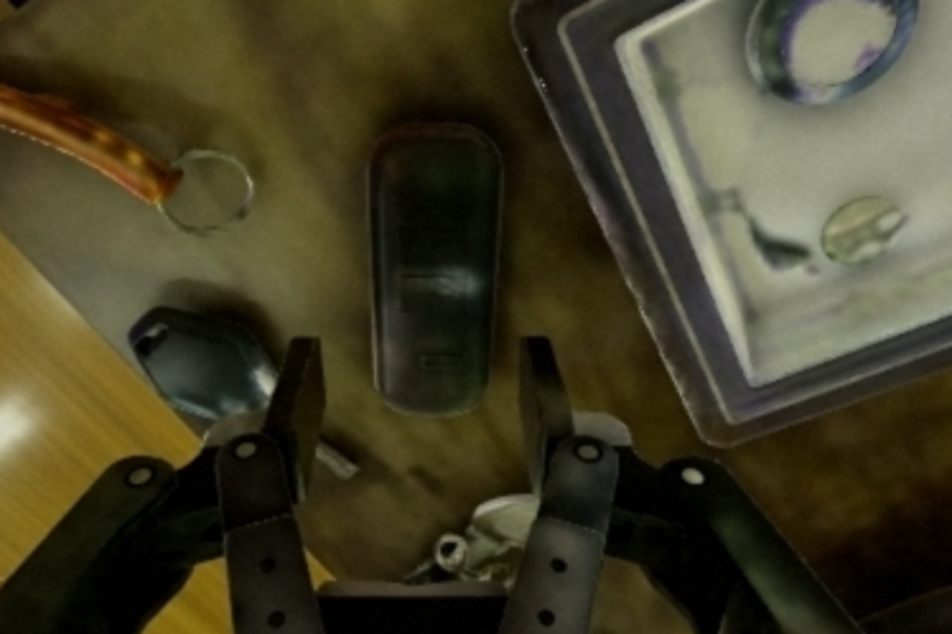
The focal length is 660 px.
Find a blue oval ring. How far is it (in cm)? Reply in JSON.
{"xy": [843, 31], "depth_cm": 15.1}
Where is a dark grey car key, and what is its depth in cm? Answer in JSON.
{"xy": [220, 370], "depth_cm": 20.0}
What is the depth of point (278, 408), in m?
0.142
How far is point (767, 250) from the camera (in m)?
0.188
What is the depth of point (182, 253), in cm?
19.6
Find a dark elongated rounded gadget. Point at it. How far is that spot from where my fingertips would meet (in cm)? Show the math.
Where the fingertips would meet: at (421, 356), depth ≈ 17.6 cm
Dark elongated rounded gadget: at (451, 232), depth ≈ 17.6 cm
Forward = object depth − fingertip depth = 17.6 − 17.6 = 0.0 cm
Right of the fingertips ≈ 0.8 cm
Down from the fingertips ≈ -3.3 cm
Total distance = √(forward² + right² + down²) = √(0.0² + 0.8² + (-3.3)²) = 3.4 cm
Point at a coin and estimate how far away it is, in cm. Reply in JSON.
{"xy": [869, 232], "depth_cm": 18.3}
